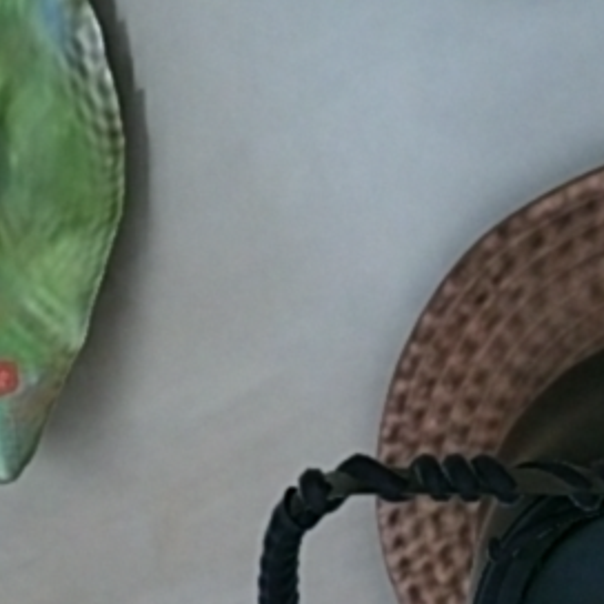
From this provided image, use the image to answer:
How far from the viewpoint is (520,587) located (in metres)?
0.212

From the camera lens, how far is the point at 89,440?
1.053ft

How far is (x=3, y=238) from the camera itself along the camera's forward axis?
0.283 metres

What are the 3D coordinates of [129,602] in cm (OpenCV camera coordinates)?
(-4.5, 7.9, 32.6)

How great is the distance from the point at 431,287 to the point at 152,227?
69mm

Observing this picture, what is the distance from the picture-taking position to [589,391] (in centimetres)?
23.4

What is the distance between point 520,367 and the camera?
272mm

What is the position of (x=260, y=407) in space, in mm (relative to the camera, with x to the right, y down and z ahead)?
(-10, 26, 303)

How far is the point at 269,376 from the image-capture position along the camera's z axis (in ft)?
0.987

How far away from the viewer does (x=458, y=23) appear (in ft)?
0.890

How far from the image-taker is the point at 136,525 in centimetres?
32.1

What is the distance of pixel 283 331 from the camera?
0.976ft

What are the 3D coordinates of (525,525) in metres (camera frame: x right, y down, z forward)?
(0.038, 0.037, 0.207)
